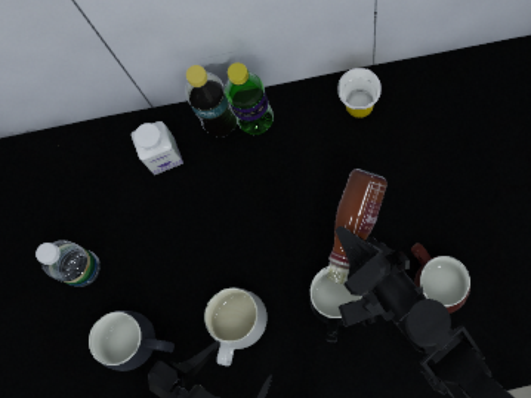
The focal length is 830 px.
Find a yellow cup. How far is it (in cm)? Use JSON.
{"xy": [360, 89], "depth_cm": 149.9}
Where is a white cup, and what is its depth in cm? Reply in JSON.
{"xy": [240, 324], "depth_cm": 136.1}
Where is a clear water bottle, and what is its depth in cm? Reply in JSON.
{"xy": [70, 261], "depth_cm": 126.1}
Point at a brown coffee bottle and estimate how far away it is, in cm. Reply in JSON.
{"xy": [357, 219], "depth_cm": 118.4}
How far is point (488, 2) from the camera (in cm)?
138.1
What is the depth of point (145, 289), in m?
1.381
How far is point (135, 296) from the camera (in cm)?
137.6
